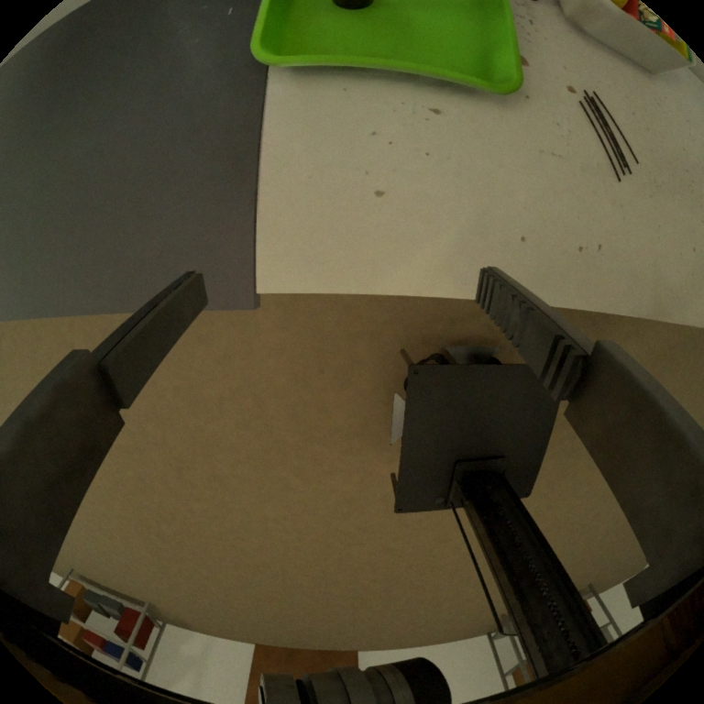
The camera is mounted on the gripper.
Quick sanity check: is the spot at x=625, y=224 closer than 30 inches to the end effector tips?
yes
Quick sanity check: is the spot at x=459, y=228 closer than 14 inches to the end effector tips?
yes
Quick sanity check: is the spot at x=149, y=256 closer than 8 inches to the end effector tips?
no
